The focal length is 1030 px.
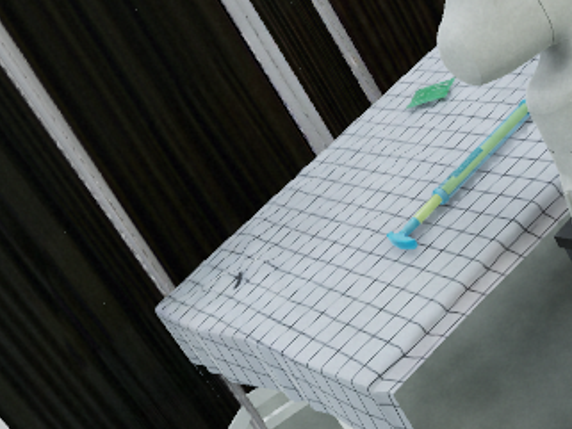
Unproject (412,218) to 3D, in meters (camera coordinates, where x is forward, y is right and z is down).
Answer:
(1.722, 0.214, 0.006)

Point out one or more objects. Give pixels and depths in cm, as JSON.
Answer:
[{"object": "blue toy", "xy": [499, 132], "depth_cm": 179.6}]

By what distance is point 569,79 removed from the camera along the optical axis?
131.2 cm

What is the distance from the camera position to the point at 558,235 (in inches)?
57.54

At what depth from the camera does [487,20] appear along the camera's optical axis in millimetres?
1258

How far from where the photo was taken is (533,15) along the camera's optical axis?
4.133ft

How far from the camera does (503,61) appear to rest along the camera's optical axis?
4.177ft

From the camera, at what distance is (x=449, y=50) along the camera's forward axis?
128.2 cm

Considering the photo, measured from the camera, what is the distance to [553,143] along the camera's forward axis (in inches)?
53.88

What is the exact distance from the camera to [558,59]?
1.331m
